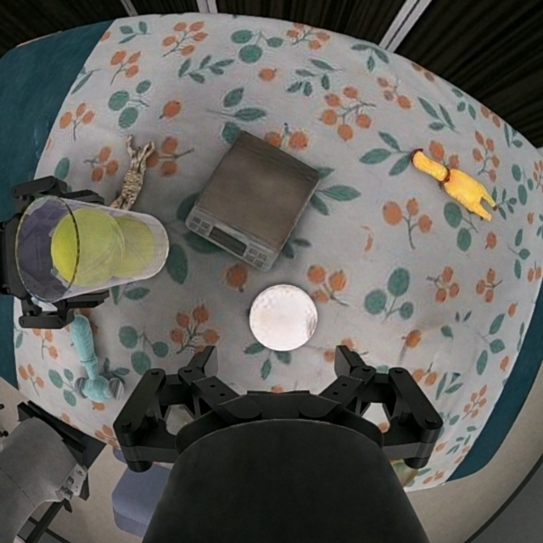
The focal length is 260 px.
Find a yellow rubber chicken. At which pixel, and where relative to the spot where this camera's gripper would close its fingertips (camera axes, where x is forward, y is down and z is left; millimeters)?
(468,193), offset (71, -161, -245)

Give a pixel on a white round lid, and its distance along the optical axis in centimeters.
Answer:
(291, 314), 29.1 centimeters

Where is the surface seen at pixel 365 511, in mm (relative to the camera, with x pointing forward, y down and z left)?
(33, 45, -18)

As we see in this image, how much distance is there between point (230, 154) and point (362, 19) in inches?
26.10

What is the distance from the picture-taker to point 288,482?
40 millimetres

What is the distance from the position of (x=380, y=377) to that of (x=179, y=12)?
106.2 cm

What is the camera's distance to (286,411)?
0.103 meters

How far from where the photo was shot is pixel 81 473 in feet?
1.014

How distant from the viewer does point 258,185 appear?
0.267 m

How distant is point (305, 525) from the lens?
0.097 feet

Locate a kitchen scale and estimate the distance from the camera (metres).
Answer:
[235,209], 0.269 metres

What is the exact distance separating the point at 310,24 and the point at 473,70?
0.474 m

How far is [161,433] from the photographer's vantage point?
0.091 metres

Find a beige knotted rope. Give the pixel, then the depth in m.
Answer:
(127, 187), 0.268 m

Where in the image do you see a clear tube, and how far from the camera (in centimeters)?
[109, 249], 17.0 centimeters

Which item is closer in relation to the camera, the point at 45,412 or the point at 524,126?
the point at 45,412

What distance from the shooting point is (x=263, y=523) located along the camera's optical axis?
1.20 inches

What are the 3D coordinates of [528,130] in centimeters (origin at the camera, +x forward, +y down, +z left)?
(40.0, -38.4, -69.9)

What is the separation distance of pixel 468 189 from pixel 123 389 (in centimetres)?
52.8

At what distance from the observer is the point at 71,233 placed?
155 millimetres

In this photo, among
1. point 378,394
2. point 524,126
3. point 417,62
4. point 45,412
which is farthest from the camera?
point 417,62
